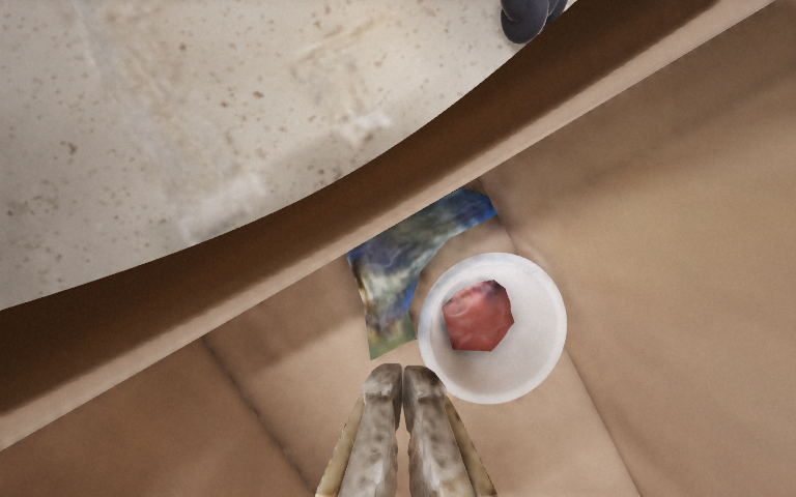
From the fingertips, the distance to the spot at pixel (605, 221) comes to 14 centimetres.
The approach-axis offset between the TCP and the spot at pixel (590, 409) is 7 centimetres.
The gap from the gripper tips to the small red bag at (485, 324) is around 16 centimetres.
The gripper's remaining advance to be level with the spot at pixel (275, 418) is 5 centimetres.
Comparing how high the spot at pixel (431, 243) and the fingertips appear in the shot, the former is higher.
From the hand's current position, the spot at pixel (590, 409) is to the right.
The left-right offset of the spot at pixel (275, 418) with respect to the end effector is 13 centimetres left.
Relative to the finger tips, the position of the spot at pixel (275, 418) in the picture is lower.
